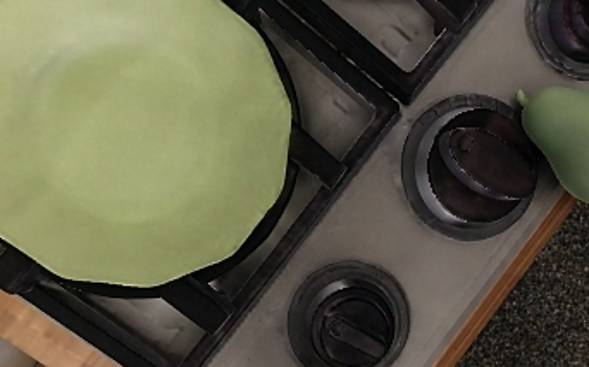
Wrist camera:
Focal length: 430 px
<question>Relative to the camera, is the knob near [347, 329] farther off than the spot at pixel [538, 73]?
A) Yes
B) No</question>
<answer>B</answer>
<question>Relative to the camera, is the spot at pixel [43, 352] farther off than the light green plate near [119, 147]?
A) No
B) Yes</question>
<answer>B</answer>
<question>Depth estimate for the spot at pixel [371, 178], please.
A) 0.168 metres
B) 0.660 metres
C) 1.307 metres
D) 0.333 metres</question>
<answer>A</answer>
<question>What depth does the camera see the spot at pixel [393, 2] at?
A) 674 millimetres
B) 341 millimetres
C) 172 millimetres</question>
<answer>C</answer>
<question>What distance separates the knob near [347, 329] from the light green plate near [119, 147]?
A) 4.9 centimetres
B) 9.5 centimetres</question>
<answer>B</answer>
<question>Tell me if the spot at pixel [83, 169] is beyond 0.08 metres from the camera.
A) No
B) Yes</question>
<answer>B</answer>
